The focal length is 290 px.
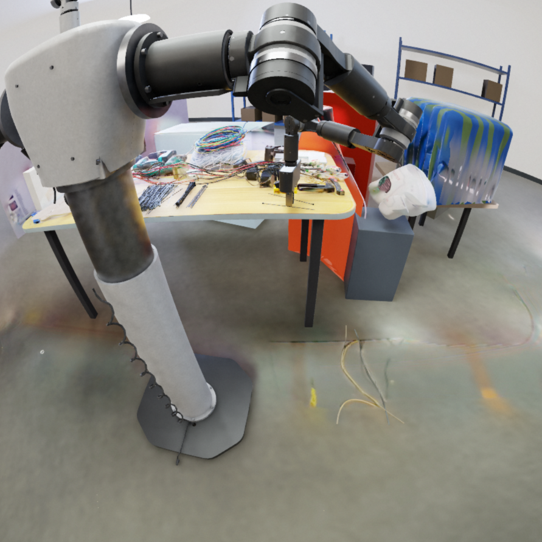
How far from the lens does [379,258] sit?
1.447m

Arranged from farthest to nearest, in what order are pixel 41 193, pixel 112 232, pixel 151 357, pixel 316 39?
pixel 41 193 > pixel 151 357 > pixel 112 232 > pixel 316 39

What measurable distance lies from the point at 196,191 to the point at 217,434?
1.022 m

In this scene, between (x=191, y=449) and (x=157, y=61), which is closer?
(x=157, y=61)

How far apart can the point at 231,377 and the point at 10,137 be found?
4.061 ft

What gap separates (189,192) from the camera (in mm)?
1144

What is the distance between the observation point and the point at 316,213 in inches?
38.64

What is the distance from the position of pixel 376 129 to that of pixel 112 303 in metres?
0.800

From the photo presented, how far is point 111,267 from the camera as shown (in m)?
0.578

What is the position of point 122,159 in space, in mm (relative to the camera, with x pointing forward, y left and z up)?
(457, 277, 207)

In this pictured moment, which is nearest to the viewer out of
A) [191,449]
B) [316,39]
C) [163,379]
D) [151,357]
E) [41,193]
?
[316,39]

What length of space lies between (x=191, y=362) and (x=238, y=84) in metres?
0.848

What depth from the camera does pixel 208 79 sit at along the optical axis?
1.146 feet

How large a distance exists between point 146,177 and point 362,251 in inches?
45.31

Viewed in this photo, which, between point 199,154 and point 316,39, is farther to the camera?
point 199,154

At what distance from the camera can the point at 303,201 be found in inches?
41.59

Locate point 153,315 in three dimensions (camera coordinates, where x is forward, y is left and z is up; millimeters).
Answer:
(700, 306, -115)

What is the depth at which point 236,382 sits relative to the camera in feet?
4.100

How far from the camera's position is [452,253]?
1.926 metres

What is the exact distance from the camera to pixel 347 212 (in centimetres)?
98.8

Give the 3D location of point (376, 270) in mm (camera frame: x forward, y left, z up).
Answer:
(1501, -576, 3)

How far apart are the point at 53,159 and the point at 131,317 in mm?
427

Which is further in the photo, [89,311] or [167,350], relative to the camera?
[89,311]
